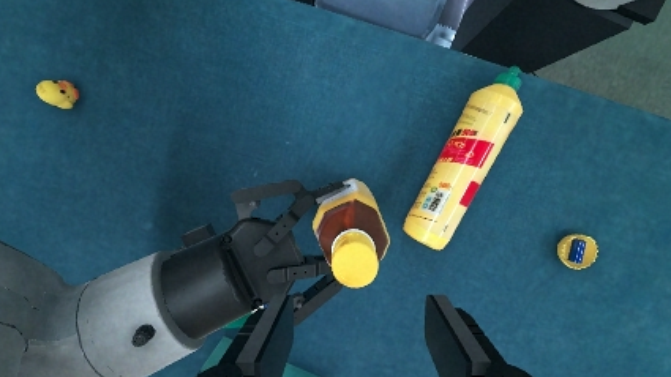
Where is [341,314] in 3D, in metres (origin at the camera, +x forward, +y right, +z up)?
(0.384, 0.012, -0.185)

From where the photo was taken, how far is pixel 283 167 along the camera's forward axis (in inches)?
14.21

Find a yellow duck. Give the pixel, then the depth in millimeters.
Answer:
(52, 89), 345 millimeters

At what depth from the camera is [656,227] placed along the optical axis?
1.085 ft

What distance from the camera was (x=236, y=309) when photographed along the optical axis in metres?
0.21

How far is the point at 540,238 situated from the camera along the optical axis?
345 mm

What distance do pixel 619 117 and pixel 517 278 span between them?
0.819 ft

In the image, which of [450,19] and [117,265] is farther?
[450,19]

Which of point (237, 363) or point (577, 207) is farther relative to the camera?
point (577, 207)

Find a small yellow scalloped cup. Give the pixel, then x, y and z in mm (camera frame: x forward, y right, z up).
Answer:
(592, 253), at (327, 346, -87)

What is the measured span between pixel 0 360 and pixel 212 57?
1.073ft

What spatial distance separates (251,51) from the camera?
13.53 inches

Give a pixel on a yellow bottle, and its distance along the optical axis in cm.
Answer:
[504, 108], 27.4 cm

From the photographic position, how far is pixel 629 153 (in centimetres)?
32.1

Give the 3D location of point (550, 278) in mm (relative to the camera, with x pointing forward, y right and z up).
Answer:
(352, 307, -128)

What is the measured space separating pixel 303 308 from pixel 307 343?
0.627ft

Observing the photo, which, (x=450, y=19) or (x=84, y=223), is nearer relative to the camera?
(x=84, y=223)

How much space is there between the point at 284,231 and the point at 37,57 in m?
0.42

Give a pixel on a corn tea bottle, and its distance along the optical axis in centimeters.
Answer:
(348,210), 19.3 centimeters

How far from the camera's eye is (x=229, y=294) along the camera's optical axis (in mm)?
206

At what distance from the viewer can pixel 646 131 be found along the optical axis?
0.32 m
